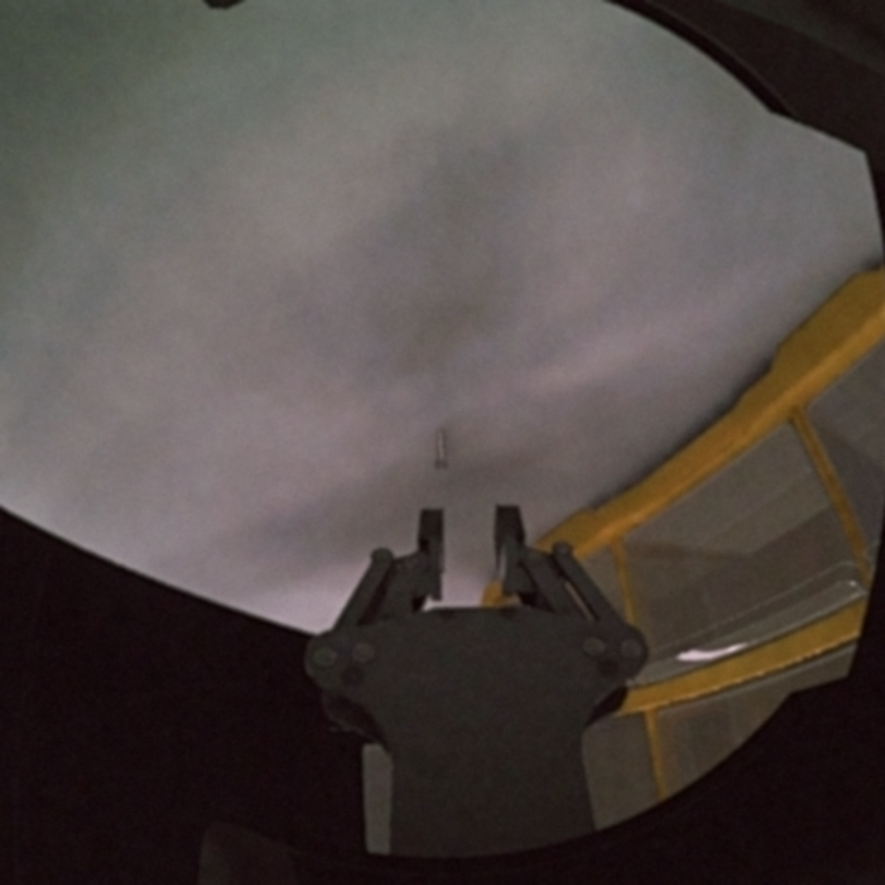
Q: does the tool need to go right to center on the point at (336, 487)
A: no
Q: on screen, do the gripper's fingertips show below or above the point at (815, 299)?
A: below
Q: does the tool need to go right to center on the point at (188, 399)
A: no
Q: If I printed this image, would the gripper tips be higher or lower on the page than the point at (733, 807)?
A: higher
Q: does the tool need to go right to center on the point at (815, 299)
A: yes
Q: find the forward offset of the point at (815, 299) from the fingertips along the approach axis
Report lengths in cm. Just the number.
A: 1.5
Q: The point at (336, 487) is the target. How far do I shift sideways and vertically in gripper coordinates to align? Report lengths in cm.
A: left by 6.4 and down by 2.3
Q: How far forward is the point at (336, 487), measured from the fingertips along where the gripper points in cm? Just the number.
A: 5.1
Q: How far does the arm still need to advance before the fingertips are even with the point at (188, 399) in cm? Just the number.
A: 2.1
